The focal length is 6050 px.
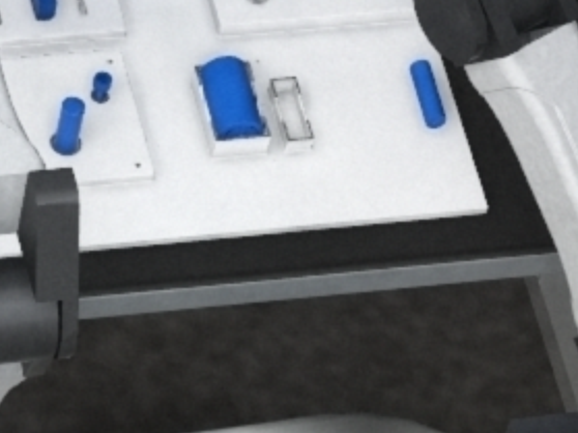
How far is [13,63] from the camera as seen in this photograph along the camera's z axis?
13.526 ft

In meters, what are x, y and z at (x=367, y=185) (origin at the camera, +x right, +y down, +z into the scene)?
(0.054, -0.021, 4.117)

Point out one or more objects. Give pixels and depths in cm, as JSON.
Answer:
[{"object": "wide blue cylinder", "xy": [220, 92], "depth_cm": 410.7}]

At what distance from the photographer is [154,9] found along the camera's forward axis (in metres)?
4.182

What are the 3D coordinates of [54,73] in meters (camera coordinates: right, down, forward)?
(-0.159, -0.097, 4.123)

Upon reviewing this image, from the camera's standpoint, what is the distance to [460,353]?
502.5cm

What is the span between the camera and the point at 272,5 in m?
4.183

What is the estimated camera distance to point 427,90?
4.157m

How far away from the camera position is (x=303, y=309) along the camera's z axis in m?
5.027

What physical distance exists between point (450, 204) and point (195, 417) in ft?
2.830

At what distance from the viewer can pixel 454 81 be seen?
4.193 meters

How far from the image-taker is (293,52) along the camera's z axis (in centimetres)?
417.8
